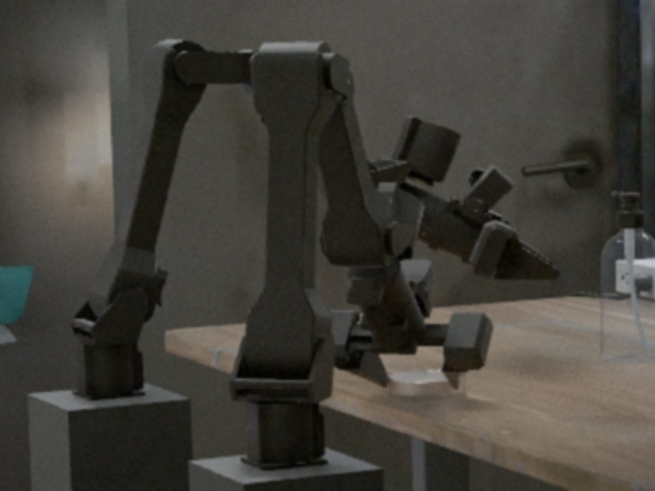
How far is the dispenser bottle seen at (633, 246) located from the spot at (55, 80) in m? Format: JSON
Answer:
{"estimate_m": 1.78}
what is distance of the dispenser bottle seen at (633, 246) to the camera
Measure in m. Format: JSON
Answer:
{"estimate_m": 3.23}
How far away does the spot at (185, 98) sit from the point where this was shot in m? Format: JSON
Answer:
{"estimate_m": 3.12}
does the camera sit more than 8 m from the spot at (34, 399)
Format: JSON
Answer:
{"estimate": false}
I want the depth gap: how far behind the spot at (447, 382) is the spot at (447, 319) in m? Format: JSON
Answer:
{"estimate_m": 0.63}
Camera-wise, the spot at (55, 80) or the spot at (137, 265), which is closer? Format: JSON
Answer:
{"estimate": "spot at (137, 265)"}
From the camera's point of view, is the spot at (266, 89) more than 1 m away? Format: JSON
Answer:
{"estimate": true}
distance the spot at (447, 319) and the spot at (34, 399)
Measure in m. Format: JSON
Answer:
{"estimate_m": 0.72}
